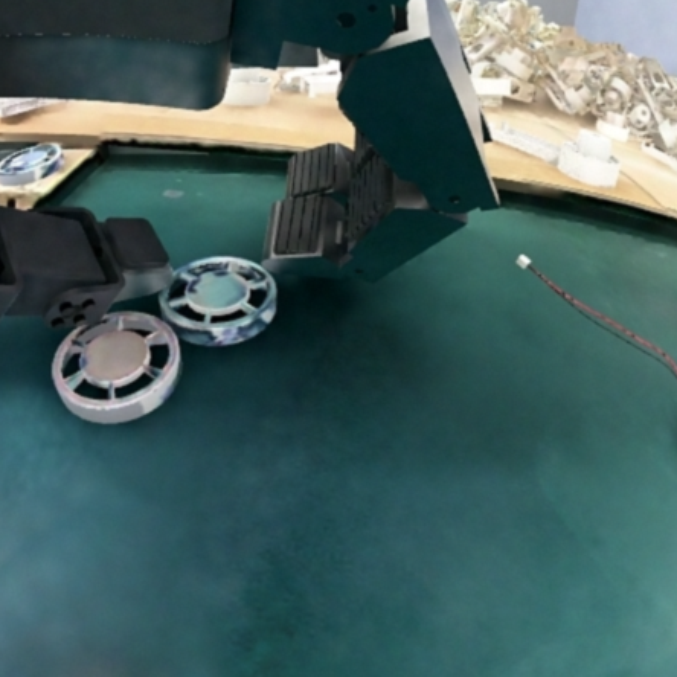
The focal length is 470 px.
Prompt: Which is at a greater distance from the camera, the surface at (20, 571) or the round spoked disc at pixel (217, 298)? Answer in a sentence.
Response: The round spoked disc at pixel (217, 298) is farther.

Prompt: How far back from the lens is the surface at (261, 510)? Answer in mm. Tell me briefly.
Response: Estimated at 105 mm.

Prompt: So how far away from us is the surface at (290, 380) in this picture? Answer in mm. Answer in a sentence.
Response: The surface at (290, 380) sits about 135 mm away.

